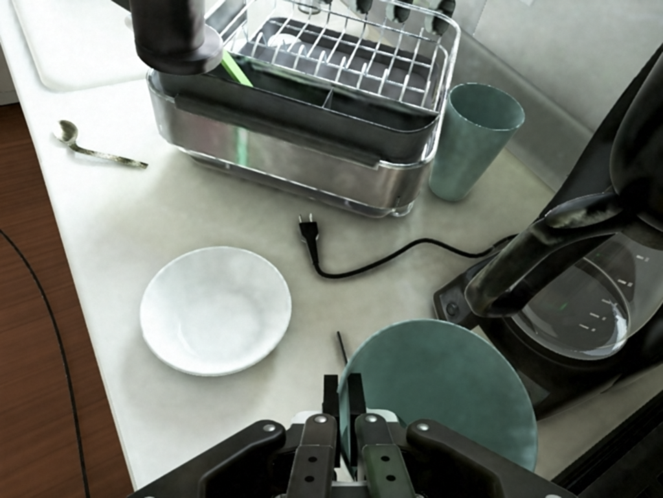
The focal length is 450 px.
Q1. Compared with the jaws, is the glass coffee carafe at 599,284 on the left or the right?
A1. right

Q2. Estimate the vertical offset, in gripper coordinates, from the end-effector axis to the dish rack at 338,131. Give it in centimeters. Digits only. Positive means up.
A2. +15

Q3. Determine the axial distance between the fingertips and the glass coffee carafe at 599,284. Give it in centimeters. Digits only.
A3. 16

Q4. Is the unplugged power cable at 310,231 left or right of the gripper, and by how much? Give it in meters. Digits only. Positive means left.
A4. +0.03

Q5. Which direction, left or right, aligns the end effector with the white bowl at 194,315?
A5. left

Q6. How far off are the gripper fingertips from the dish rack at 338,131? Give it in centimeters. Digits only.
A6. 29

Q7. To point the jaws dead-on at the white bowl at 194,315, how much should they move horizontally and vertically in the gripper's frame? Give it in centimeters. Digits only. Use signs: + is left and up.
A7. [+14, -3]

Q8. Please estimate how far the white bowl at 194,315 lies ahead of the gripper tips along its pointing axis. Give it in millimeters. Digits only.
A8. 229

